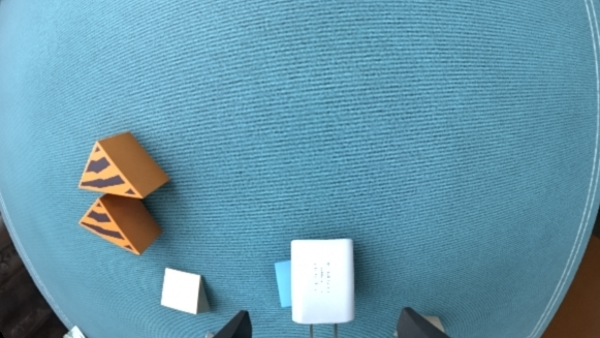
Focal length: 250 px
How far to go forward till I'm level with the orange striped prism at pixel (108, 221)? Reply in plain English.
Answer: The along-axis distance from the fingertips to the orange striped prism at pixel (108, 221) works out to 0.028 metres.
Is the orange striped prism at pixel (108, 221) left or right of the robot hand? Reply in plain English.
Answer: Compared with the jaws, the orange striped prism at pixel (108, 221) is off to the left.
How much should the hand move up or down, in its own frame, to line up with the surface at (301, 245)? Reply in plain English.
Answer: Seen from the wrist camera, the surface at (301, 245) sits off the gripper axis vertically, at 0.015 metres up.
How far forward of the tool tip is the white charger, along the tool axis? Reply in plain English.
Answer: Counting only the direction the gripper points, the white charger is ahead of the jaw tips by 0.024 metres.
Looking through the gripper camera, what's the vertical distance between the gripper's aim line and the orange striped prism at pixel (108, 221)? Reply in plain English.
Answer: In the eye-in-hand camera, the up/down gap between the gripper's aim and the orange striped prism at pixel (108, 221) is 0.022 metres up.
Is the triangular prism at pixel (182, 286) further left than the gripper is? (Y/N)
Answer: Y
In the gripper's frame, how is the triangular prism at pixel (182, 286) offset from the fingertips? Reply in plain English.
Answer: The TCP reaches the triangular prism at pixel (182, 286) after a tool-frame translation of 0.095 metres left, 0.038 metres down and 0.048 metres forward.
